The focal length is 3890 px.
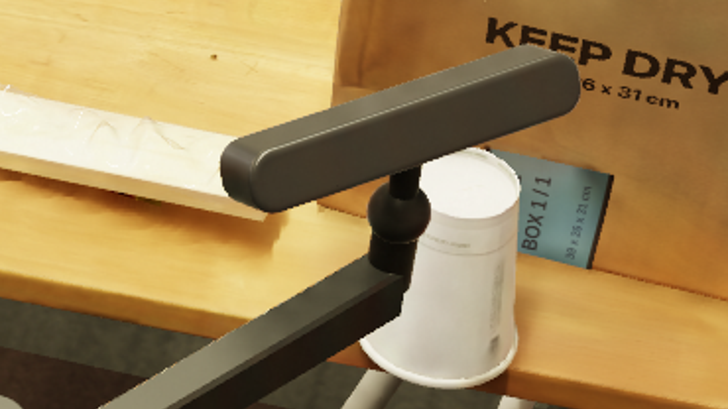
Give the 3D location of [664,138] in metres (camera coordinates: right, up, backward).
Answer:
(0.161, 0.035, -2.092)

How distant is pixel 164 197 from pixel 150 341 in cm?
121.8

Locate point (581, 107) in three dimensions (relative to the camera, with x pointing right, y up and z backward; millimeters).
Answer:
(117, 52, -2090)

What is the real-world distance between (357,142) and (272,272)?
0.415m

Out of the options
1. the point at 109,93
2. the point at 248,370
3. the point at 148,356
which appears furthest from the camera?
the point at 148,356

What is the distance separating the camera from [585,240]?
7.042 ft

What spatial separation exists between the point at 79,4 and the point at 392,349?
1.127 ft

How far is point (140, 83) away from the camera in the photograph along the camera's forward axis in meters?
2.237

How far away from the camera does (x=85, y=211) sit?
7.037ft

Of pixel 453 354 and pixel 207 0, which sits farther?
pixel 207 0

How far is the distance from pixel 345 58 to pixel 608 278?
0.197 meters

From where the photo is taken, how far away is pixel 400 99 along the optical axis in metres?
1.737

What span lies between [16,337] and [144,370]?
4.48 inches

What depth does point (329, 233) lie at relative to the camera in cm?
215.7

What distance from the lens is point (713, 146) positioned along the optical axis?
2088 mm

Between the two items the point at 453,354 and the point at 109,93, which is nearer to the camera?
the point at 453,354

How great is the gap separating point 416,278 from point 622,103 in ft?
0.495

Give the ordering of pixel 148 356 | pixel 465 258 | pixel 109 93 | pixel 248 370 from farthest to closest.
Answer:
1. pixel 148 356
2. pixel 109 93
3. pixel 465 258
4. pixel 248 370

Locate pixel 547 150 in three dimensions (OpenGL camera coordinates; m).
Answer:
(0.100, 0.029, -2.115)

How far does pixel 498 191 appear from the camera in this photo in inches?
80.41

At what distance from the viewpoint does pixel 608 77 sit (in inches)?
81.62

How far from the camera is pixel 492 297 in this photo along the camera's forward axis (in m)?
2.050
